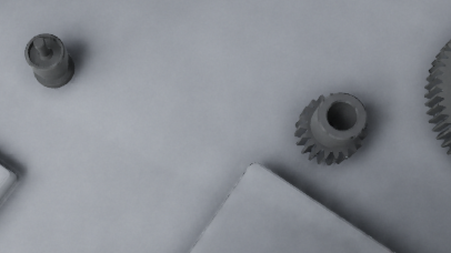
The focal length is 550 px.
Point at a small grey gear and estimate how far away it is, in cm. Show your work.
Pixel: (340, 109)
Edges: (294, 133), (367, 124)
Size in the image = sqrt((367 - 294)^2 + (133 - 124)^2) = 74 px
Real size: about 2.4 cm
Depth = focal length * real size / size in the image = 550 * 2.4 / 74 = 17.8 cm
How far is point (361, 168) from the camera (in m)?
0.19
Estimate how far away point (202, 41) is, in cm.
20.3
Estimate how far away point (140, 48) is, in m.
0.20
